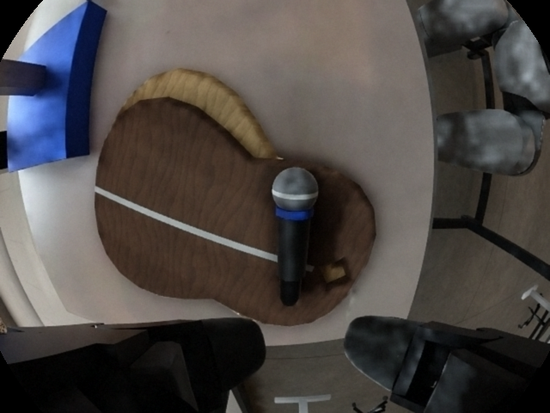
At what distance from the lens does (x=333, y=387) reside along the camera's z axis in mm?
1307

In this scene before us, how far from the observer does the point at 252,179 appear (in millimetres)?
106

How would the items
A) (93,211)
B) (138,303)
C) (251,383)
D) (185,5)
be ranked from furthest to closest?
1. (251,383)
2. (138,303)
3. (93,211)
4. (185,5)

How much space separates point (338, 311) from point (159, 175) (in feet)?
0.487

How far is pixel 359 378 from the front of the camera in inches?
49.95

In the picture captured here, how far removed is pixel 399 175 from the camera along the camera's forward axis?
0.111 meters

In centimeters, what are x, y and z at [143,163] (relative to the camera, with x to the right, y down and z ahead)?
(-7.5, -2.4, 10.5)

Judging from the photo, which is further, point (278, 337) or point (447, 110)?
point (447, 110)

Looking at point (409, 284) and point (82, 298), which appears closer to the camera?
point (409, 284)

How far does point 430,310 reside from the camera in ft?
3.460

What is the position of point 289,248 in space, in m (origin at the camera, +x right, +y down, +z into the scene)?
(0.007, 0.019, 0.098)

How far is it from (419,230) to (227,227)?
123 mm

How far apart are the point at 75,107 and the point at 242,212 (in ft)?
0.447

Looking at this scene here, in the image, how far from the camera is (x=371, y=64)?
9.4 centimetres

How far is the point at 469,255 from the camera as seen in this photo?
37.04 inches

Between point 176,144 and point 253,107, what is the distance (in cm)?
4.5

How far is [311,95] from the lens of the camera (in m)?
0.101
